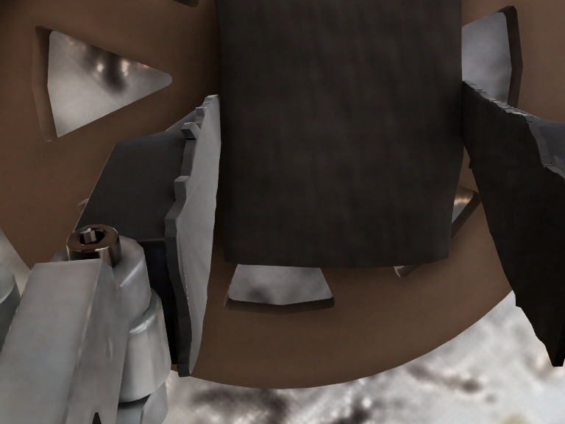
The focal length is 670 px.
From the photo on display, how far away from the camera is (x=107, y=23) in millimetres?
134

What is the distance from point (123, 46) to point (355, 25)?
0.047 meters

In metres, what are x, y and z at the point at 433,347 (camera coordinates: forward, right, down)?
(0.138, 0.031, 0.028)

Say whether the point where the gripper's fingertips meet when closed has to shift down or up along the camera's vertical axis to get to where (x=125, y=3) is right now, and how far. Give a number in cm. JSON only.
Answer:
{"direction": "up", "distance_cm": 2.0}

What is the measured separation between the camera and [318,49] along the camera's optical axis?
0.398 feet

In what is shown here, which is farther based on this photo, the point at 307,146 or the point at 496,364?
the point at 496,364

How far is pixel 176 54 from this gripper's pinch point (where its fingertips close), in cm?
3.3

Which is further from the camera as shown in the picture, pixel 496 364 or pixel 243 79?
pixel 496 364

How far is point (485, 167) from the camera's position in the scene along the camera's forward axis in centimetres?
11.1

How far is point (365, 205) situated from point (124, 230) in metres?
0.059

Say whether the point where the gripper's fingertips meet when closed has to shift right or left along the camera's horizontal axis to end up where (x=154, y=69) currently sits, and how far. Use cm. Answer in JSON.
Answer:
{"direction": "left", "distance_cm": 3.8}

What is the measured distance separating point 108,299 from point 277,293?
8.8 centimetres

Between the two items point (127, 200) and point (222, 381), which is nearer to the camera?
point (127, 200)

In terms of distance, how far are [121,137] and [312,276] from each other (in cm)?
5.0

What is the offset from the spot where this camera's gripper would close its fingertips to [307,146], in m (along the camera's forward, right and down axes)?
(-0.008, -0.006, 0.009)

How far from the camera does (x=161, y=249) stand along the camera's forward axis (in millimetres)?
76

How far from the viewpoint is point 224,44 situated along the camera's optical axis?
12.2 cm

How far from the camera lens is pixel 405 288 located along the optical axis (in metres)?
0.137

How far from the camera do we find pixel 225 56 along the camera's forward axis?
0.402 feet

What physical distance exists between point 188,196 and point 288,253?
0.049 metres

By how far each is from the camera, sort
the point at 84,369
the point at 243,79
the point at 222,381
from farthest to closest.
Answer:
the point at 222,381 > the point at 243,79 > the point at 84,369

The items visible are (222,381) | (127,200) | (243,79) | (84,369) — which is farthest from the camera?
(222,381)

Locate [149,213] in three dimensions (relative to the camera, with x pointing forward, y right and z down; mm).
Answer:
(80, -16, 0)

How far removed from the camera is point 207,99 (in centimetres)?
11.8

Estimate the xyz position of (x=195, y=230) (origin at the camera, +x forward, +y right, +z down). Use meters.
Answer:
(0.090, -0.012, 0.003)

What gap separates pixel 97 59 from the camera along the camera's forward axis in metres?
0.143

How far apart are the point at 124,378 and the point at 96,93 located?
8.7 cm
